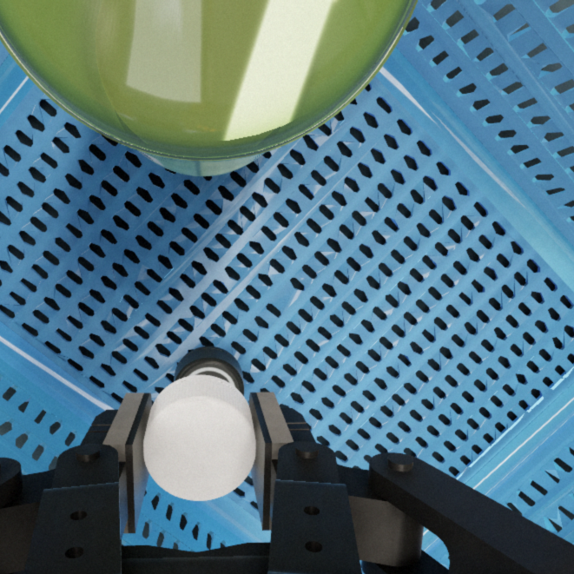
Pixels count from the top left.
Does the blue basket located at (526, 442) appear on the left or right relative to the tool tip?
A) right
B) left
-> A)
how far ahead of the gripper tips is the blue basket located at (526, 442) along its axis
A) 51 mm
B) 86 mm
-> B)
